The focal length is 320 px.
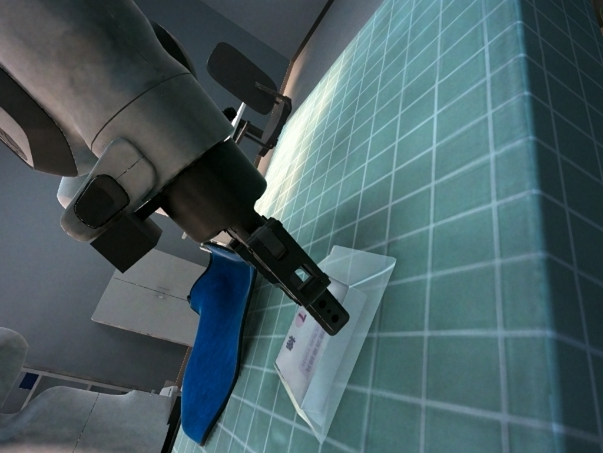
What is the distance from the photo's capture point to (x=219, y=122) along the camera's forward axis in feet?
0.71

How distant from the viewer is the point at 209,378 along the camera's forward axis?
462 millimetres

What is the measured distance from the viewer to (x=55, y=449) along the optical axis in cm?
54.4

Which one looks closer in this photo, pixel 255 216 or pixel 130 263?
pixel 130 263

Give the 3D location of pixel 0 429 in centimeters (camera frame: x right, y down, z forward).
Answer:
(-49.4, 33.2, 52.3)

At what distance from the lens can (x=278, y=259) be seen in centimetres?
20.9

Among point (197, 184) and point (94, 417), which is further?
point (94, 417)

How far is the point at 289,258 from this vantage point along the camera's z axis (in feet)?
0.66

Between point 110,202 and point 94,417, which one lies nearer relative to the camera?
point 110,202

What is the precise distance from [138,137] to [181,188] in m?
0.04

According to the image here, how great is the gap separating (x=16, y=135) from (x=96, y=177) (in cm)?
9.3

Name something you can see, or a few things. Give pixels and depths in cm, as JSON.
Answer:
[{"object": "white rectangular box", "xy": [325, 376], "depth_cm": 24.6}]

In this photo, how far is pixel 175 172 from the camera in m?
0.20

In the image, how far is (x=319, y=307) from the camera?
9.03 inches

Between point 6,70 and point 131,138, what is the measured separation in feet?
0.31

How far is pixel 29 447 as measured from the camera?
1.739 feet

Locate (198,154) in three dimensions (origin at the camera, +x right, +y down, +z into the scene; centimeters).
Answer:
(-6.6, -4.6, 20.4)

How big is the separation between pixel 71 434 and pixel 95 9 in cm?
67.2
